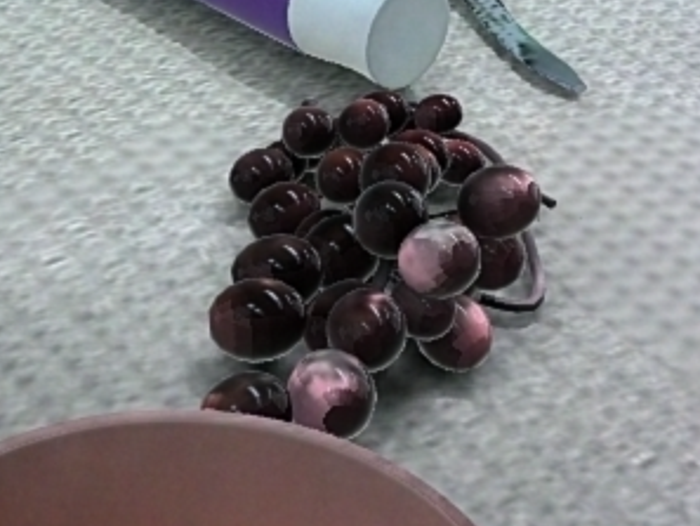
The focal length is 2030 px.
* **measured depth of the point at (342, 185):** 0.465 meters
* **est. distance the point at (328, 463) to the point at (604, 522):** 0.154 meters
* **estimated depth of the point at (328, 463):** 0.259 meters
* **viewer distance to the point at (604, 522):** 0.401 meters
* **the point at (552, 161) distance from the point at (361, 102):** 0.062 meters
* **distance from the point at (342, 185) to the point at (677, 168):** 0.104 meters
* **the point at (677, 168) depth value:** 0.523 meters
* **camera-to-point at (352, 81) distance:** 0.549 meters
